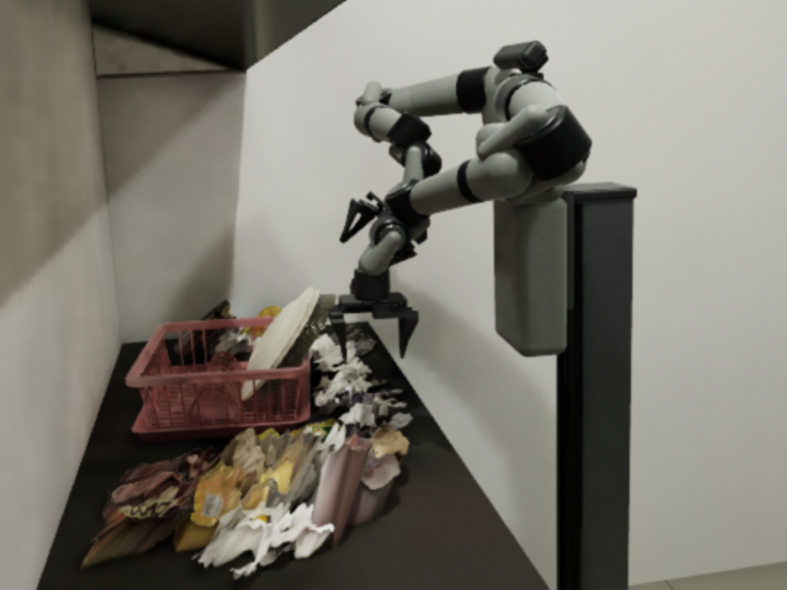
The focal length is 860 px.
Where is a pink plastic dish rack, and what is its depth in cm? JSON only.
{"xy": [201, 376], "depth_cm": 145.9}
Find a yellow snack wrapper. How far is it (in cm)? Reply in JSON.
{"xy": [203, 523], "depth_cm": 113.2}
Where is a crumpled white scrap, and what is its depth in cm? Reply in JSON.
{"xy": [261, 510], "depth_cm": 115.9}
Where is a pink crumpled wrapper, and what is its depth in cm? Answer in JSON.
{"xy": [330, 494], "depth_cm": 116.6}
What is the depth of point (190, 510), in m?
1.13
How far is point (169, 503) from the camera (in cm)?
117.1
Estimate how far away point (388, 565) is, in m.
1.07
